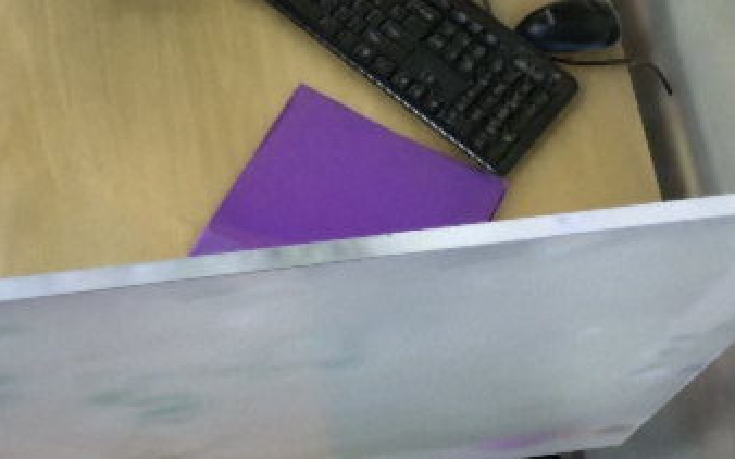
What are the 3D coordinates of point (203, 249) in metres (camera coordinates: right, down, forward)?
(-0.157, 0.019, 1.359)

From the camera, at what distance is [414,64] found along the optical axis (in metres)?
1.454

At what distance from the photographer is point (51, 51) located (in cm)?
143.2

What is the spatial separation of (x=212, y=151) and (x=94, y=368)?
0.497 m

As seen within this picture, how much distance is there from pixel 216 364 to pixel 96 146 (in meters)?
0.479

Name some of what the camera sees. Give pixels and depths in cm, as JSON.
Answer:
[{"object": "black keyboard", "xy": [486, 61], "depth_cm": 146.0}, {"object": "black mouse", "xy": [596, 20], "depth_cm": 148.4}]

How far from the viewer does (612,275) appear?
94.9 cm

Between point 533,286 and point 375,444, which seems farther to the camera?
point 375,444

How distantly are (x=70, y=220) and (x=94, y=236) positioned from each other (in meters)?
0.028

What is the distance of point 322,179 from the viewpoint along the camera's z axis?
140.5cm

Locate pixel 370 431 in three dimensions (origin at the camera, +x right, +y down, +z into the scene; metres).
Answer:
(0.003, 0.176, 1.230)

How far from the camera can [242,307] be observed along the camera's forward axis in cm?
88.3

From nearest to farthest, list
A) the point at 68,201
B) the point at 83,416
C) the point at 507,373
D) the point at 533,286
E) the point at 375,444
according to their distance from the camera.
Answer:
the point at 533,286 → the point at 83,416 → the point at 507,373 → the point at 375,444 → the point at 68,201

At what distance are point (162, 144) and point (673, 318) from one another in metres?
0.569

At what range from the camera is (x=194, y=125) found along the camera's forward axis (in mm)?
1418

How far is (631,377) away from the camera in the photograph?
1212mm

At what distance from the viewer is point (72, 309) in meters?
0.836

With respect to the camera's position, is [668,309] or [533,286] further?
[668,309]
